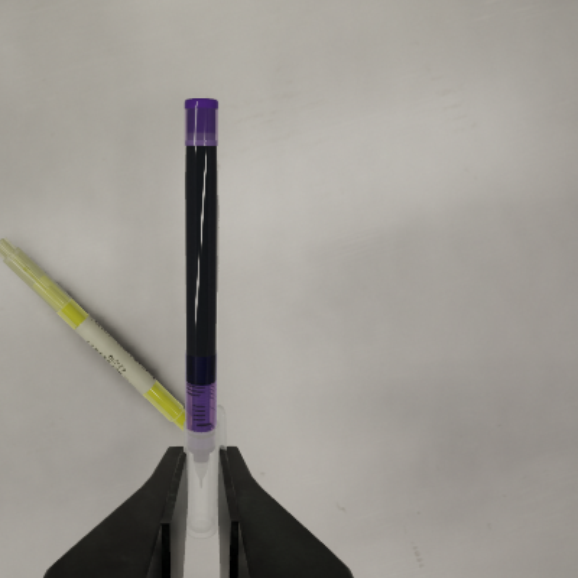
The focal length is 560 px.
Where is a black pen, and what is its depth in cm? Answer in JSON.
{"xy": [197, 149], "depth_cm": 15.8}
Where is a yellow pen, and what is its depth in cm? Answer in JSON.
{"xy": [126, 370], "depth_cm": 27.5}
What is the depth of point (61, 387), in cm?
28.9
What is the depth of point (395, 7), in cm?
24.4
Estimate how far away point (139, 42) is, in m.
0.25
